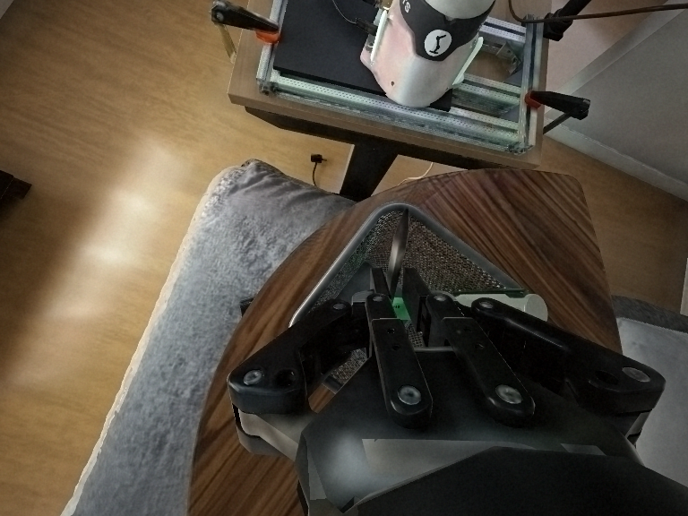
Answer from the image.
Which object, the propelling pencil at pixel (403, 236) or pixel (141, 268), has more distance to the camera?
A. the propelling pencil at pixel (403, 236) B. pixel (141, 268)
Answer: B
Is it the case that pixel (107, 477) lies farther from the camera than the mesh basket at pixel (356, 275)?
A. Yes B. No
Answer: A
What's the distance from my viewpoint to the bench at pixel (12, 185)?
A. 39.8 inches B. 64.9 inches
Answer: A
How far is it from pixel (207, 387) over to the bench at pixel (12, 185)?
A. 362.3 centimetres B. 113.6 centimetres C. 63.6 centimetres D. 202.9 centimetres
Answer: B
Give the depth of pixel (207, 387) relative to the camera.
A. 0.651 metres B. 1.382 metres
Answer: A
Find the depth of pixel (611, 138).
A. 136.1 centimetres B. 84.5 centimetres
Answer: A
